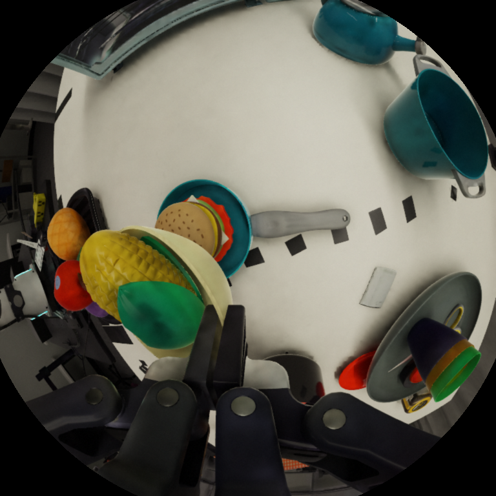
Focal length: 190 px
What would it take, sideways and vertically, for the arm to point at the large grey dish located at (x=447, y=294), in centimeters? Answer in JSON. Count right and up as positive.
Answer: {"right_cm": 30.4, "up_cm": -5.9}
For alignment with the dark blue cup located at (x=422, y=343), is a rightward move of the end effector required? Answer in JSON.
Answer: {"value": true}
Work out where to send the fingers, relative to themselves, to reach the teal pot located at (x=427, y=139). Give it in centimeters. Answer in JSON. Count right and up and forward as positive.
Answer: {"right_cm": 15.8, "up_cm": 11.3, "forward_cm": 4.6}
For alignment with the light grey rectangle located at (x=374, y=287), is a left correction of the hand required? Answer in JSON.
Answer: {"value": false}
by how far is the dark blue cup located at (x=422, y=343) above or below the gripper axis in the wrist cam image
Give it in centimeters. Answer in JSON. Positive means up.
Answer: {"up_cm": -10.1}
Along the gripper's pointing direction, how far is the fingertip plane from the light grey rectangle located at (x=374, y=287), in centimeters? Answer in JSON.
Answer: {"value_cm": 10.2}
